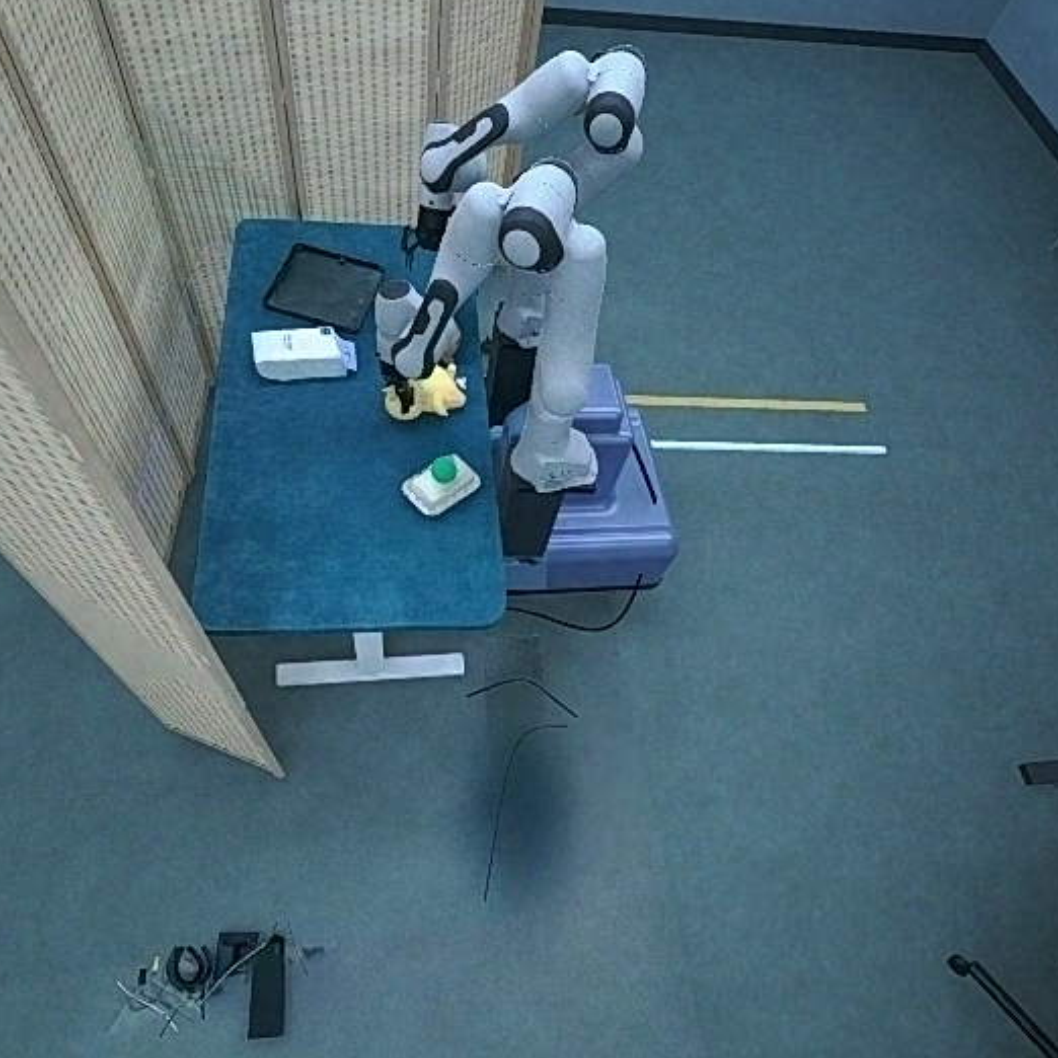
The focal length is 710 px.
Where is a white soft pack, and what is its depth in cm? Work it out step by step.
Location: (305, 351)
Endpoints: (255, 357), (354, 349)
Apparent span = √((354 − 255)² + (357 − 349)²) = 99 px
Physical span ≈ 26.2 cm
Distance = focal length × physical span ÷ apparent span = 710 × 26.2 ÷ 99 = 187.9 cm
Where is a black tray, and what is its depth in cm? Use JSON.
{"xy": [317, 296], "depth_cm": 202.4}
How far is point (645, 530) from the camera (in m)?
2.203
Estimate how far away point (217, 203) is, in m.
2.275
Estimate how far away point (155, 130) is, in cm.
199.7
